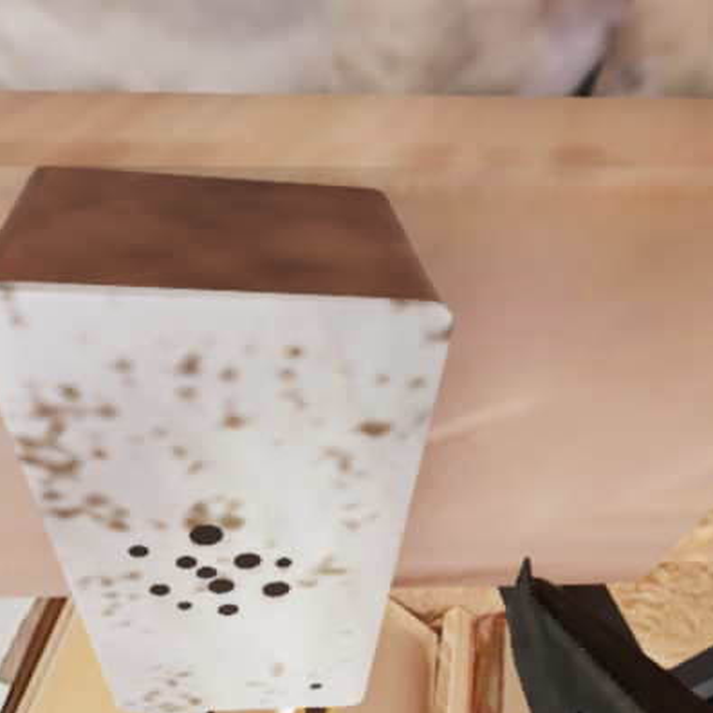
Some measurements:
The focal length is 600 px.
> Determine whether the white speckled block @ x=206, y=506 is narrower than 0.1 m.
Yes.
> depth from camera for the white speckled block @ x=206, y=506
That's 0.097 m.
